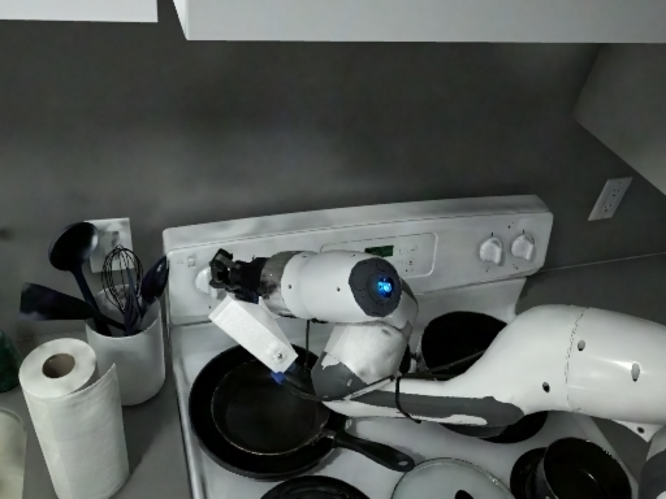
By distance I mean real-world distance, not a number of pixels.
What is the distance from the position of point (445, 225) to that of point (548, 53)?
346mm

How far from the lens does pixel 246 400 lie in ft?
3.580

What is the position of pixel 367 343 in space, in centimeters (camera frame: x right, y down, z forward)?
(4.2, 11.4, 74.1)

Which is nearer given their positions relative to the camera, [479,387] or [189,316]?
[479,387]

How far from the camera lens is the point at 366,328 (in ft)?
2.458

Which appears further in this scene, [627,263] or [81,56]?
[627,263]

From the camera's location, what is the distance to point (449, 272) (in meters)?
1.200

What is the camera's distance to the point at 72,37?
0.812 m

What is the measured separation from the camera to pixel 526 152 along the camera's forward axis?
120.5 centimetres

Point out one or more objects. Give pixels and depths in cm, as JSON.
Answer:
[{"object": "black kitchen utensil", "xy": [35, 308], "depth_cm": 85.6}, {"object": "white paper towel roll", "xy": [73, 433], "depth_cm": 79.5}, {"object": "dark spoon", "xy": [150, 280], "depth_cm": 101.2}, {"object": "small black frying pan", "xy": [243, 399], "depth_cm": 109.3}, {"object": "black ladle", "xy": [70, 239], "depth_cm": 95.8}]

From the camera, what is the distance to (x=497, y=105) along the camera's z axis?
43.36 inches

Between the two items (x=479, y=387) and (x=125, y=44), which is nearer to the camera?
(x=479, y=387)

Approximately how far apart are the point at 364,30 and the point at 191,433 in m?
0.817

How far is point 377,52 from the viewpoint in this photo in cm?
95.6

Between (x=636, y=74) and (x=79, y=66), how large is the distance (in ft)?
2.876

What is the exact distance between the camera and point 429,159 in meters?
1.135

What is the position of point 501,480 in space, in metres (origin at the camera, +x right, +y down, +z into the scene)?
(0.293, 0.402, 1.068)

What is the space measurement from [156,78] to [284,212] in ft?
1.105
